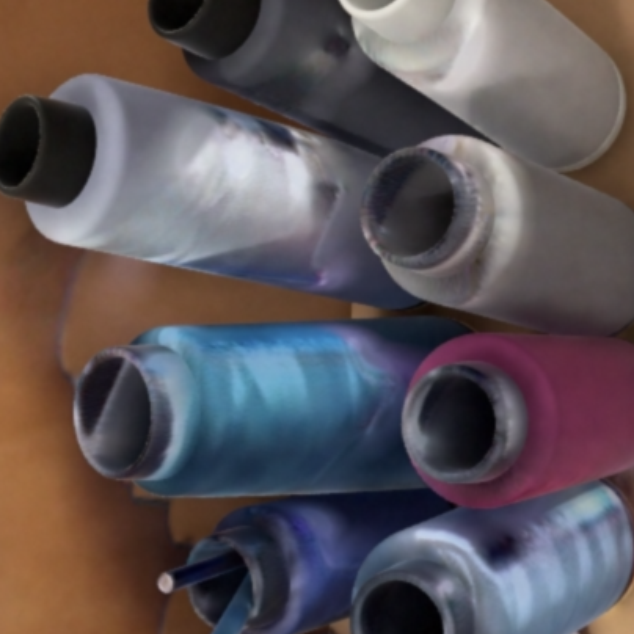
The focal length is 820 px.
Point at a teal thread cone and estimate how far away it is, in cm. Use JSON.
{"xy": [168, 400], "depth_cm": 19.7}
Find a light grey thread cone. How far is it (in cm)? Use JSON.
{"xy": [482, 248], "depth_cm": 18.5}
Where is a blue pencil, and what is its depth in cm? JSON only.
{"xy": [240, 601], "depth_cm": 23.4}
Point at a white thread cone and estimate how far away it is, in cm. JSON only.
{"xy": [512, 76], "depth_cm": 21.8}
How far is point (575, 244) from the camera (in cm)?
20.3
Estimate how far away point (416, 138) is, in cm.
27.7
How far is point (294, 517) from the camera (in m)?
0.25
